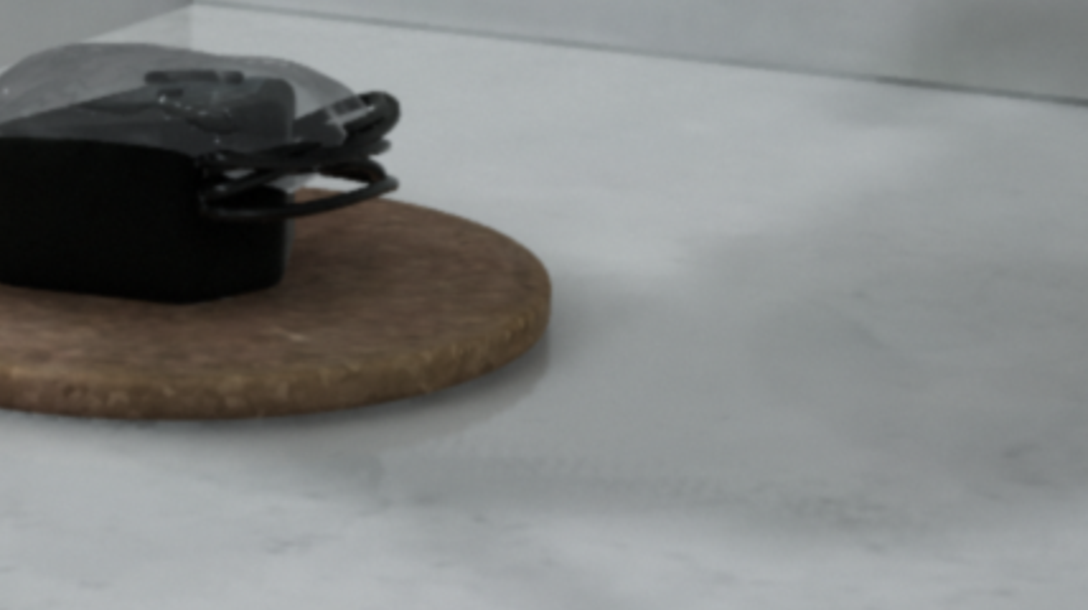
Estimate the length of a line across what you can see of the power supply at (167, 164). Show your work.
True size ≈ 6.1 cm
Edges: (152, 304), (181, 48)
Size in the image = sqrt((181 - 152)^2 + (304 - 48)^2) = 258 px
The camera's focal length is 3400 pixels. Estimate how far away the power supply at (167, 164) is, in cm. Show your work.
Distance from the camera = focal length * true size / size in the image = 3400 * 6.1 / 258 = 80.4 cm
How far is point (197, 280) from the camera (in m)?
0.798
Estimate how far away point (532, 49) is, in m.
1.155
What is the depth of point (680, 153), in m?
1.010
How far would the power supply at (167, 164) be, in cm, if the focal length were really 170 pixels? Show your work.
Distance from the camera = focal length * true size / size in the image = 170 * 6.1 / 258 = 4.0 cm
